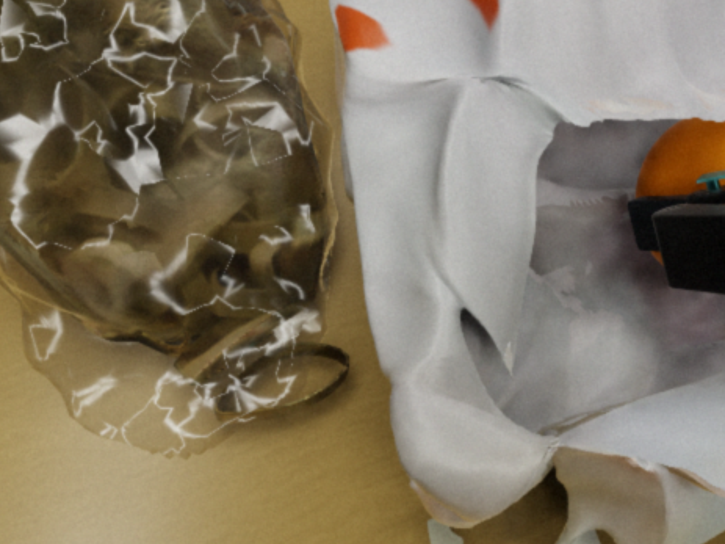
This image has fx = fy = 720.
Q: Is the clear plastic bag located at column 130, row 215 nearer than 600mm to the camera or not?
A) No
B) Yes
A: B
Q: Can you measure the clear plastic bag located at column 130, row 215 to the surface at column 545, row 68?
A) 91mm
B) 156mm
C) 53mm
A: B
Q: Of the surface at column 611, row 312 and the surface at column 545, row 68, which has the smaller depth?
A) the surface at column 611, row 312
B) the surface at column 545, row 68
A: B
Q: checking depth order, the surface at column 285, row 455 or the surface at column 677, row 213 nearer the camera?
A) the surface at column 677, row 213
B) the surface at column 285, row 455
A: A
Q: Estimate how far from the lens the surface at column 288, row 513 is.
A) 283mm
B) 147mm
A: A
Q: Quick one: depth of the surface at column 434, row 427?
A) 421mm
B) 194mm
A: B
